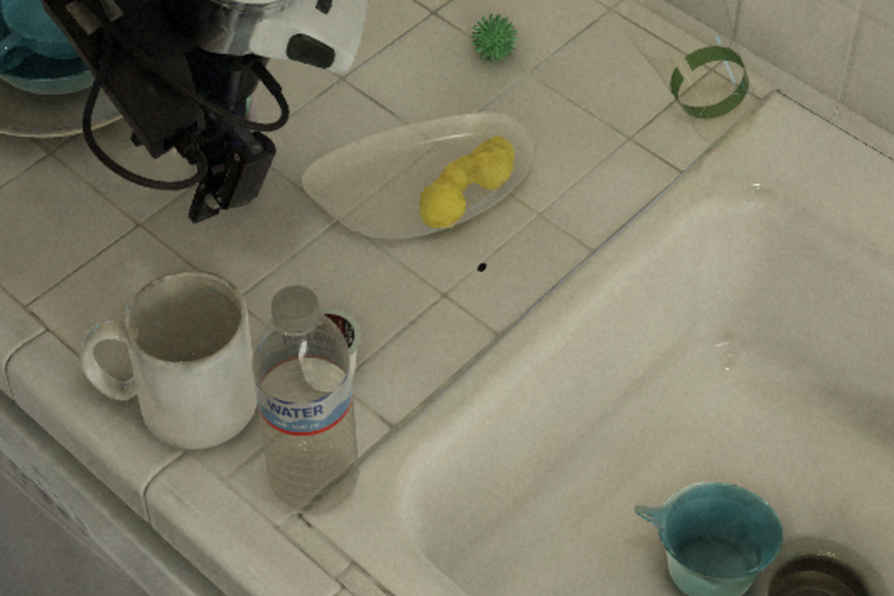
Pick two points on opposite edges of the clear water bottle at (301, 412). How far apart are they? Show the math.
Real span: about 6.1 cm
Edge pixels: (260, 418), (354, 405)
Span in pixels = sqrt((354 - 260)^2 + (418 - 405)^2) = 95 px
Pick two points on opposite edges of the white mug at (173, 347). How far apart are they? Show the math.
Real span: about 12.4 cm
Edge pixels: (134, 297), (239, 431)
Span in pixels = sqrt((239 - 134)^2 + (431 - 297)^2) = 170 px
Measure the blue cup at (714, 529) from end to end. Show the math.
Real span: about 9.0 cm
Edge pixels: (689, 484), (748, 588)
Span in pixels = sqrt((748 - 689)^2 + (588 - 484)^2) = 120 px
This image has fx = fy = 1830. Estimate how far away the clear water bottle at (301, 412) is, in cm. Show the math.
Distance from the camera = focal length * real span / span in pixels = 1830 * 6.1 / 95 = 117.5 cm
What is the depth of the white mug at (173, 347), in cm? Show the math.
Distance from the camera = focal length * real span / span in pixels = 1830 * 12.4 / 170 = 133.5 cm
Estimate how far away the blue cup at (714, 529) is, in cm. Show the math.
Distance from the camera = focal length * real span / span in pixels = 1830 * 9.0 / 120 = 137.2 cm
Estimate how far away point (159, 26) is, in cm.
114.2
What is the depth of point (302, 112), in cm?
152.3
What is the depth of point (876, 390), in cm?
149.8
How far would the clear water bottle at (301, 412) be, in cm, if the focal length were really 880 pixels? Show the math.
Distance from the camera = focal length * real span / span in pixels = 880 * 6.1 / 95 = 56.5 cm
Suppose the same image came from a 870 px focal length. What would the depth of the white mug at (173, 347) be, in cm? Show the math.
Distance from the camera = focal length * real span / span in pixels = 870 * 12.4 / 170 = 63.5 cm
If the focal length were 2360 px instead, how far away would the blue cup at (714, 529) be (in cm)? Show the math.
Distance from the camera = focal length * real span / span in pixels = 2360 * 9.0 / 120 = 177.0 cm
